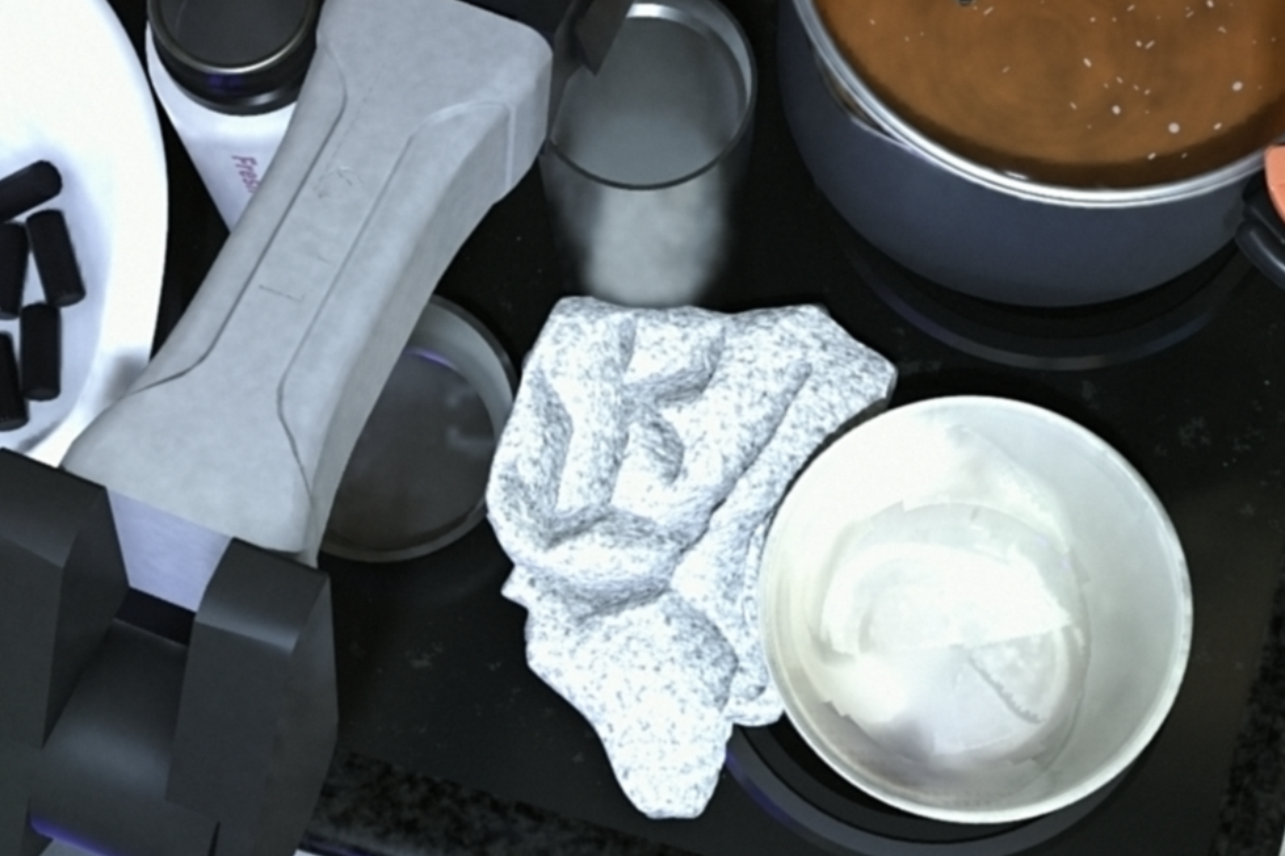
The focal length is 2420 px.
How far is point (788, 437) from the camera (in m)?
0.912
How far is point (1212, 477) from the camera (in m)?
0.974
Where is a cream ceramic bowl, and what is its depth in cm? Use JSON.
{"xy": [924, 557], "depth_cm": 94.4}
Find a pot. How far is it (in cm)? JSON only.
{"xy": [1048, 259], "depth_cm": 90.2}
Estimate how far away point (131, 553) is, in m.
0.632
